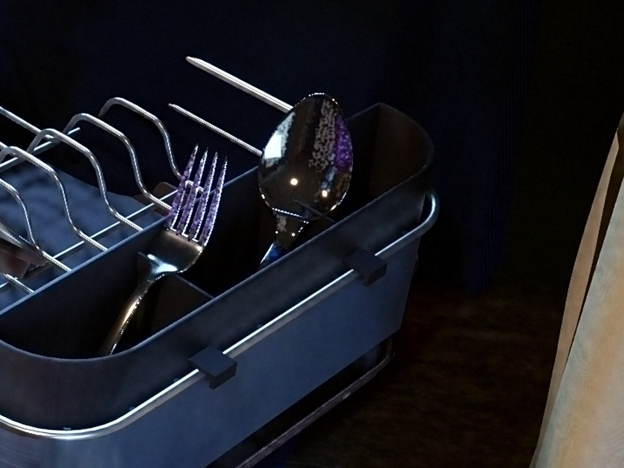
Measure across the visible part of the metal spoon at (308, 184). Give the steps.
Physical span ≈ 4.6 cm
Endpoints: (258, 182), (348, 186)
Apparent span = √((348 - 258)² + (186 - 182)²) = 90 px
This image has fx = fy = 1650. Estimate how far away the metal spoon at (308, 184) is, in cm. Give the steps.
Depth = focal length × physical span / apparent span = 1650 × 4.6 / 90 = 84.3 cm
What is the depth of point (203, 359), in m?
0.763
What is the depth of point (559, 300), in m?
1.040
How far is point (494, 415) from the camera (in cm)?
94.3
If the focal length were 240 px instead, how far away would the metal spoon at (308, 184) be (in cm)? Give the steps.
Depth = focal length × physical span / apparent span = 240 × 4.6 / 90 = 12.3 cm
